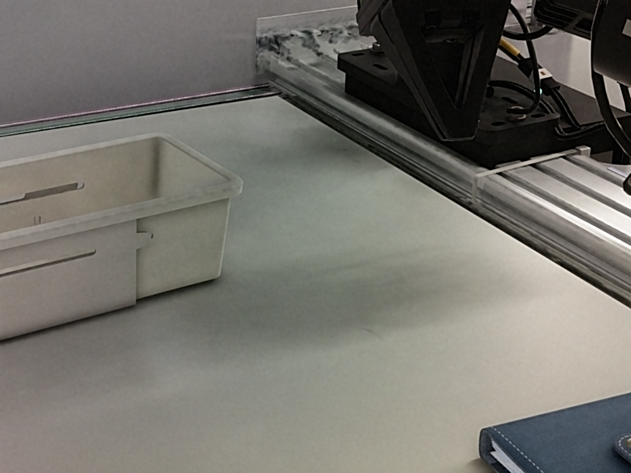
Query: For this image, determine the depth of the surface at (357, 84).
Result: about 110.3 cm
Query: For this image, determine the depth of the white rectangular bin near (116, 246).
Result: about 76.8 cm
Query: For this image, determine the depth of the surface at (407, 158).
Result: about 103.6 cm
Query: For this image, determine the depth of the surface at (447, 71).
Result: about 101.8 cm
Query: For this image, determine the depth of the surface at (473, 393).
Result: about 71.5 cm
